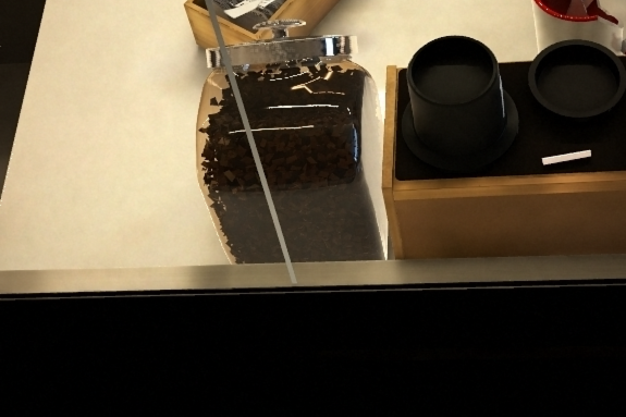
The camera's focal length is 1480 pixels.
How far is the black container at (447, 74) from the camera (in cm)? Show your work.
Real span ≈ 10.2 cm
Edge pixels: (460, 35), (460, 172)
Span in the image = 172 − 35 = 137 px
Distance from the camera = focal length × real span / span in the image = 1480 × 10.2 / 137 = 110.2 cm
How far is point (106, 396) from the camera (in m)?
1.21
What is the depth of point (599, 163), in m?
1.09
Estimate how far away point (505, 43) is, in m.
1.43
